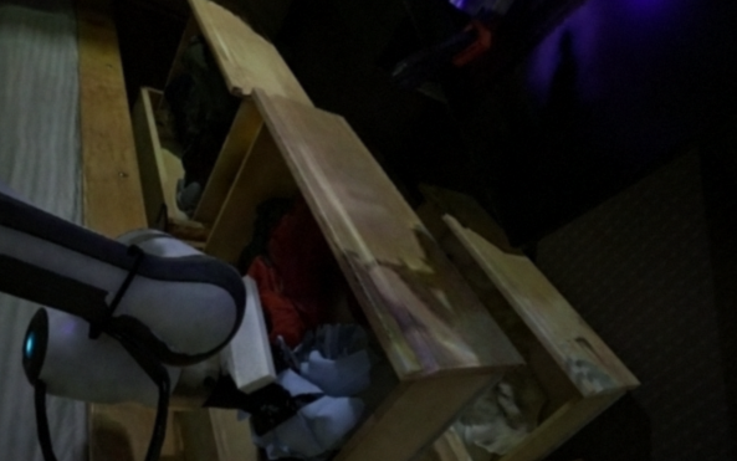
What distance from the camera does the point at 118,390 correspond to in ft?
1.471

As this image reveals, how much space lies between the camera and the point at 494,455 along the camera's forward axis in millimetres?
1137

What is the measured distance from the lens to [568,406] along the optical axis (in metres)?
0.879

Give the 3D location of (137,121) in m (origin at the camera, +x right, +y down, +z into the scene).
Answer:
(-0.702, -0.332, 1.435)

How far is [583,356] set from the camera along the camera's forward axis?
905mm

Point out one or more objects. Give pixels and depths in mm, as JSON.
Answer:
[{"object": "drawer", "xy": [554, 323], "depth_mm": 953}]

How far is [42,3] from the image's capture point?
4.824 ft

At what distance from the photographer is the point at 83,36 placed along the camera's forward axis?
1.370 metres

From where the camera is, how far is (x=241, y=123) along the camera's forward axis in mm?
995

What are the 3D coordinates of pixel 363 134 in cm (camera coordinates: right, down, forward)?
(-1.8, -34.4, 171.5)

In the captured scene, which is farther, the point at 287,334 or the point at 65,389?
the point at 287,334

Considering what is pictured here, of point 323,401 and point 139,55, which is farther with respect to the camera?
point 139,55

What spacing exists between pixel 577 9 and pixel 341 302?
1.993 feet

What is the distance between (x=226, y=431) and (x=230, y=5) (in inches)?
45.12

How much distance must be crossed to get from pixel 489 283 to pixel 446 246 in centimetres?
19.2

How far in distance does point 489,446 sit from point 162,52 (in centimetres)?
204.7

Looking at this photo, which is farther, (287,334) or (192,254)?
(287,334)

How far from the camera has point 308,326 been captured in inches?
33.02
